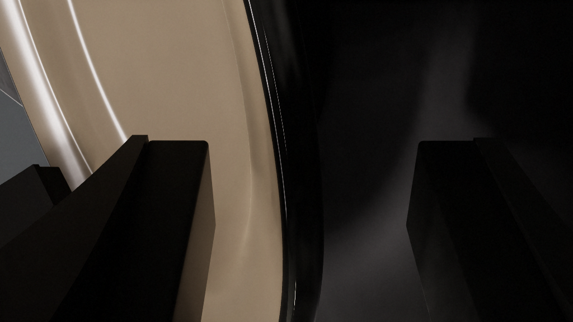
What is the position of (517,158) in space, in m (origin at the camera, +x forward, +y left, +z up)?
(0.119, -0.048, 0.001)

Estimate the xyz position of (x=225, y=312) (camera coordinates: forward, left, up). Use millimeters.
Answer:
(161, 17, -42)

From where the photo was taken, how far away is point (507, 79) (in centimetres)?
11.4

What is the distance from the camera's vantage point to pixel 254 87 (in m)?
0.098

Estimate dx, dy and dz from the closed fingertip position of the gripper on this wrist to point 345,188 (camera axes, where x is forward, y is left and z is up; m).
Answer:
(0.072, -0.013, -0.004)

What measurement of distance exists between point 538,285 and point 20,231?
0.213 m

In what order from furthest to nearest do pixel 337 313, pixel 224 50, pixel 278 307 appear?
pixel 337 313
pixel 224 50
pixel 278 307

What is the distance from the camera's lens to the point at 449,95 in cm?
12.8

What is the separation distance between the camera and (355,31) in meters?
0.146

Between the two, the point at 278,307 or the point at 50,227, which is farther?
the point at 278,307

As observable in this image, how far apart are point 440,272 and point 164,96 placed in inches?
5.23

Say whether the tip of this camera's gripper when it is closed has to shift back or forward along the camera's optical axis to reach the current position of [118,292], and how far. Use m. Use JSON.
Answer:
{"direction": "back", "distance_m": 0.034}

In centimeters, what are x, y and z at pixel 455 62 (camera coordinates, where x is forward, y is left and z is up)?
(12.3, -3.6, 2.1)

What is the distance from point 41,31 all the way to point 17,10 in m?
0.014

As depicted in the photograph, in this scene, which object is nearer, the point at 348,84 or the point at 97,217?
the point at 97,217

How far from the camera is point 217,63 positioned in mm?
149

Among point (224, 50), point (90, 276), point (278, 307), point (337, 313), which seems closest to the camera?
point (90, 276)

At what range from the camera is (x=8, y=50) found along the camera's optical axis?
0.846 feet

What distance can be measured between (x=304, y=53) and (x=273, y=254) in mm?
44

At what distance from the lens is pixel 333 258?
19.6cm

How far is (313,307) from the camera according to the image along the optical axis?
4.08 inches

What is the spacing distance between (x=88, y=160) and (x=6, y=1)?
0.076 meters

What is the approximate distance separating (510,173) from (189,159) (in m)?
0.050

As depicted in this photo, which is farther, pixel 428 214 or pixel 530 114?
pixel 530 114

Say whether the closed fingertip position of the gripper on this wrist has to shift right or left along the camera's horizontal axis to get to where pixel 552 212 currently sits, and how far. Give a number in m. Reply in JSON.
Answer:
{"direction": "right", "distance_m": 0.032}

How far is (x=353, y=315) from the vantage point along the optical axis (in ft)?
0.653

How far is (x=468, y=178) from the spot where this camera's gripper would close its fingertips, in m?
0.028
